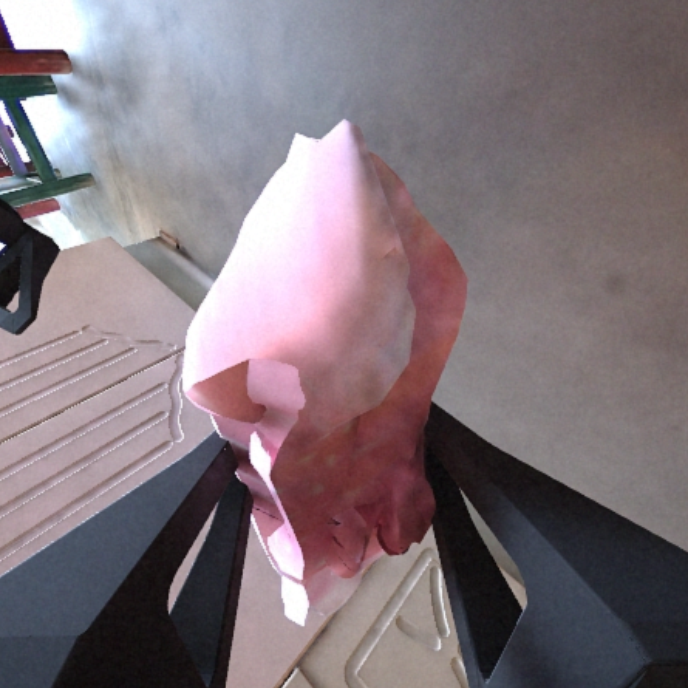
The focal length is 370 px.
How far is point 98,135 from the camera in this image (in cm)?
84.8

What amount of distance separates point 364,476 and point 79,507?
43.6cm

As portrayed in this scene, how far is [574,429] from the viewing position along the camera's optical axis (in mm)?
386

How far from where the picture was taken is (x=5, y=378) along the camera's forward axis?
48.4 centimetres

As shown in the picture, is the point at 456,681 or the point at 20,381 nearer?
the point at 456,681

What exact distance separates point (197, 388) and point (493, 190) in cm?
33.9

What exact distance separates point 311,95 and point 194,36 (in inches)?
9.17

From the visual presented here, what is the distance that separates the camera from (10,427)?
43.6 centimetres

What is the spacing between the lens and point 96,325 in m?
0.576

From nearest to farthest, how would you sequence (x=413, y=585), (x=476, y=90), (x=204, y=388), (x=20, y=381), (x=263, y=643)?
(x=204, y=388)
(x=476, y=90)
(x=263, y=643)
(x=413, y=585)
(x=20, y=381)

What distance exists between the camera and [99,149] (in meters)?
0.880

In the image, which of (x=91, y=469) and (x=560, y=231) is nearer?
(x=560, y=231)

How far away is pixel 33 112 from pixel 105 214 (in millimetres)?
431

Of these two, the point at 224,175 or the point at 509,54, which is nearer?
the point at 509,54

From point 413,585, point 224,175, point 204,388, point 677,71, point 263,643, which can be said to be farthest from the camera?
point 224,175

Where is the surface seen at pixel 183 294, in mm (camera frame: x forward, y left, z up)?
(709, 320, 98)

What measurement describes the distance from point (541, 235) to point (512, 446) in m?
0.251

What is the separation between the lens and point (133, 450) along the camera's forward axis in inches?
17.18

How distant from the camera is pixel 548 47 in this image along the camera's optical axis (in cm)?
26.3

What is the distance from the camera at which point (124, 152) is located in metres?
0.793

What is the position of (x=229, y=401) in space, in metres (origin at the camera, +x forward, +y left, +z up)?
(0.064, 0.021, -0.010)

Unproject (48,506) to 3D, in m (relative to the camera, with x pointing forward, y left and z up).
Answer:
(0.379, 0.316, -0.173)

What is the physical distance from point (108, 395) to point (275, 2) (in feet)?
1.678
